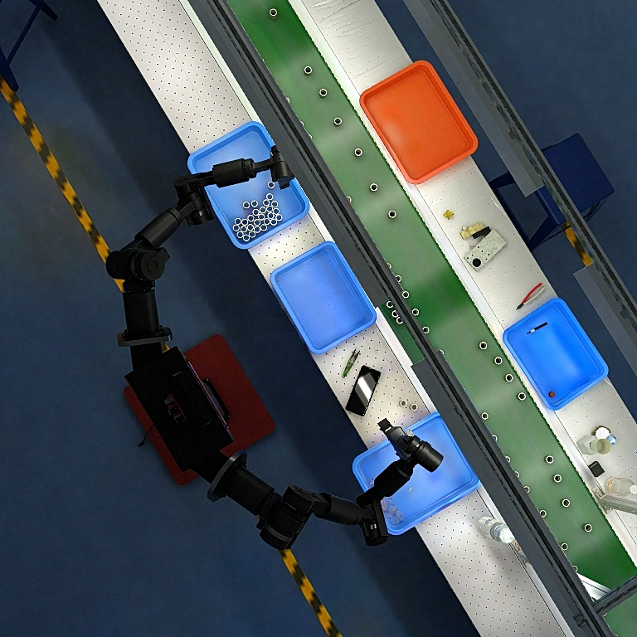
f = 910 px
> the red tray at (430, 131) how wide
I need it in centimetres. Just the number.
30
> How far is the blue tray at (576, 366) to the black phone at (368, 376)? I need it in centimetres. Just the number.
74
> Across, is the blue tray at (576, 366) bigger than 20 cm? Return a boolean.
true
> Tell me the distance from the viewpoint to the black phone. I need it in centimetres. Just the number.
312
